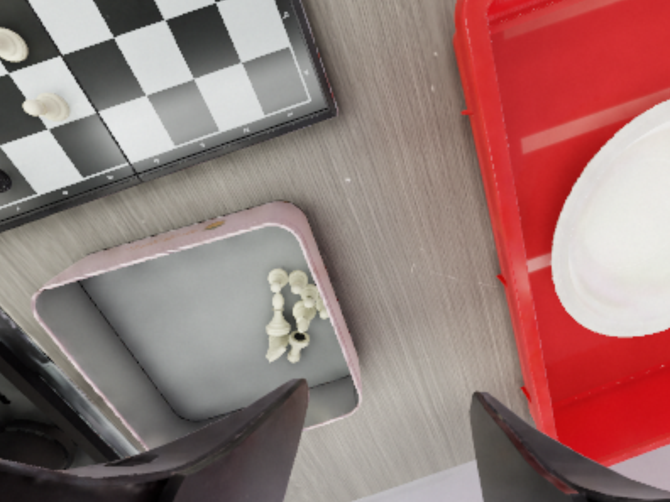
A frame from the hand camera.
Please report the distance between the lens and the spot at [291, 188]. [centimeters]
roughly 31.1 centimeters

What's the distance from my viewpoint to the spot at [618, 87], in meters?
roughly 0.279 meters

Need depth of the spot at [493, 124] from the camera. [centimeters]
roughly 21.8 centimeters

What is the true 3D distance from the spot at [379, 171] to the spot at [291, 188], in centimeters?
roughly 7.0 centimeters

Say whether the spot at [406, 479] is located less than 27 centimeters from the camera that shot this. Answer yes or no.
no

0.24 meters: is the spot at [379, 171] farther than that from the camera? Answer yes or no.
yes

